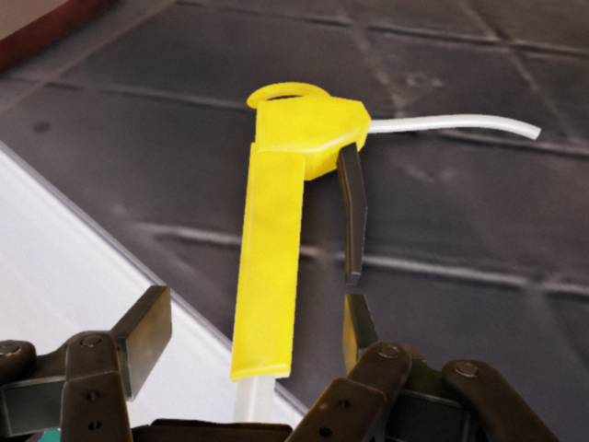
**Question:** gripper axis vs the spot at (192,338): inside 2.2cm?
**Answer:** No.

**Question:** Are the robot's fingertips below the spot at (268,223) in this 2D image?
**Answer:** Yes.

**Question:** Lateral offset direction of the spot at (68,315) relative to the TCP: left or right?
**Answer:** Confirmed: left.

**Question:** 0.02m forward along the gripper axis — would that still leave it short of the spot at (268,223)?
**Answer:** Yes.

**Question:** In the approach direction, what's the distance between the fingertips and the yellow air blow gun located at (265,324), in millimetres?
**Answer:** 6mm or so.

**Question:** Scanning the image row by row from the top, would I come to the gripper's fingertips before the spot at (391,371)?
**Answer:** Yes.

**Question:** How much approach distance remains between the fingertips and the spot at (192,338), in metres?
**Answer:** Roughly 0.042m ahead of the tips.

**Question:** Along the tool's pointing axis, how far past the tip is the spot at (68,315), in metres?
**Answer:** Roughly 0.077m ahead of the tips.

